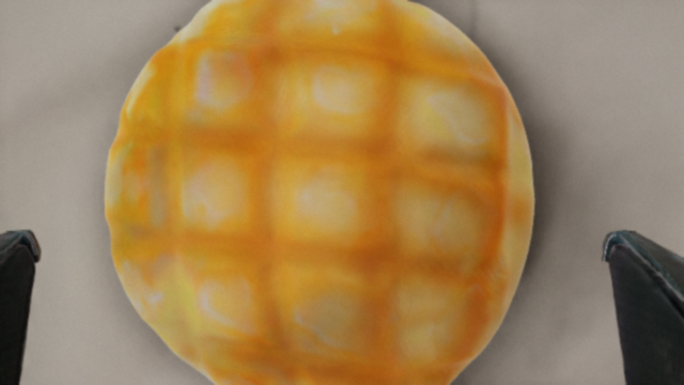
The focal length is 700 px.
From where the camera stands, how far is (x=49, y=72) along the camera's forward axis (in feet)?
0.587

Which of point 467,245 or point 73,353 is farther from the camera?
point 73,353

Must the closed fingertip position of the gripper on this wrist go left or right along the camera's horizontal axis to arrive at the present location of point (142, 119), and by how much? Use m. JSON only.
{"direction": "left", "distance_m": 0.039}

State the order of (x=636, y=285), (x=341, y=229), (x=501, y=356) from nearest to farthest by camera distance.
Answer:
(x=636, y=285), (x=341, y=229), (x=501, y=356)

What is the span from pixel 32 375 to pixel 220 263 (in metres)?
0.071

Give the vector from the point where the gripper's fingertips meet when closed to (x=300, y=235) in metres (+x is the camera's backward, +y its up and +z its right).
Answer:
(-0.031, -0.002, -0.005)

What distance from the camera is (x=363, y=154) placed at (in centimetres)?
13.8

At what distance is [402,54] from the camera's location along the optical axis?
0.144 metres

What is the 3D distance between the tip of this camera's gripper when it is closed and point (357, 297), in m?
0.036

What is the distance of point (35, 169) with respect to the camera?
0.582 feet

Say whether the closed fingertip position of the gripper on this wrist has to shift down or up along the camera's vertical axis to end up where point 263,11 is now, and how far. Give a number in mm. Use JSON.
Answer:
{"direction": "up", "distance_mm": 44}

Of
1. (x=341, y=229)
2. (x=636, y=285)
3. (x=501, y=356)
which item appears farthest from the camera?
(x=501, y=356)

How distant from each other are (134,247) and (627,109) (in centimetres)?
12.4

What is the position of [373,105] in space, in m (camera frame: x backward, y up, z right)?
(-0.138, 0.017, 0.006)

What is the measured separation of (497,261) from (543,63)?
0.195 feet

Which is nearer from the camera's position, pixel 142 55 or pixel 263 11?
pixel 263 11

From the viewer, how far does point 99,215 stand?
17.7cm

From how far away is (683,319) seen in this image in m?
0.081

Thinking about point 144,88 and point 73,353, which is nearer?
point 144,88

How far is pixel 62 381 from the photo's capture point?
174 mm

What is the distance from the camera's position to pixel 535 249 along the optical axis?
17.5 centimetres

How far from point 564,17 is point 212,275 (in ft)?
0.361

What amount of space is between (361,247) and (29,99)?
10.0 cm

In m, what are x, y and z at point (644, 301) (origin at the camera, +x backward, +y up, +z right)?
(-0.092, -0.014, 0.040)

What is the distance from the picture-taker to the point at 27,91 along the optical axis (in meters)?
0.179

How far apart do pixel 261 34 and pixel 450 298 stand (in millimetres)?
66

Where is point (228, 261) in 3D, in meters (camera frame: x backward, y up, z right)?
(-0.138, -0.014, -0.022)
